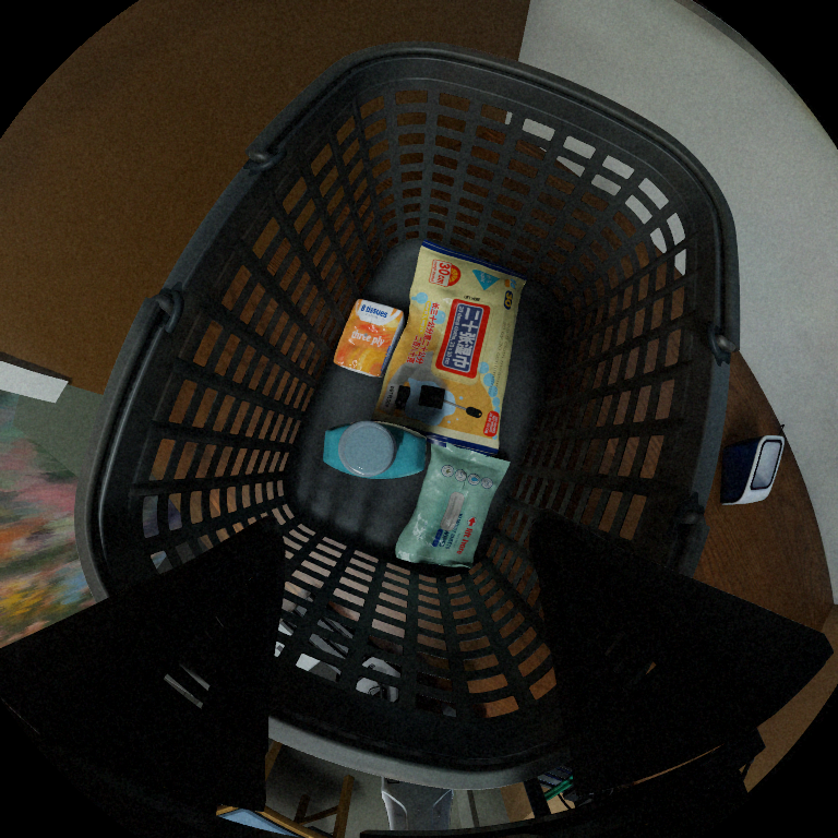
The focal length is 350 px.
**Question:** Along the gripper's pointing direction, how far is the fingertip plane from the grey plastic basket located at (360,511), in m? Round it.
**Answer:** 0.22 meters

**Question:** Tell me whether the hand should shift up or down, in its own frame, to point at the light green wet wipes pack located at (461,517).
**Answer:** down

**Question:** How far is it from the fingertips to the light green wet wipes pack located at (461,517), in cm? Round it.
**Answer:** 25 centimeters

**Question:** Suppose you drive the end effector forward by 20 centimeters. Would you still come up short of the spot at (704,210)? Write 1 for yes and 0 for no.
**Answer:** 0

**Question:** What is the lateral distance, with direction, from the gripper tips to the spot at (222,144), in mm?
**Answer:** 188 millimeters to the left

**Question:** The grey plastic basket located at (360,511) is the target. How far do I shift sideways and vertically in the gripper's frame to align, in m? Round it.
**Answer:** 0.05 meters to the left; 0.18 meters down

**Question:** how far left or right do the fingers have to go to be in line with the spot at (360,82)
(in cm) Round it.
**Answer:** 3 centimeters to the left

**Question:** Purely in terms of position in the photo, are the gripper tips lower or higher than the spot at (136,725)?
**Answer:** higher

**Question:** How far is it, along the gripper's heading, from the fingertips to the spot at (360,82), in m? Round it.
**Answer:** 0.18 meters

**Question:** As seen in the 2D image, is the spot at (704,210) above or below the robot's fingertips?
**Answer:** above

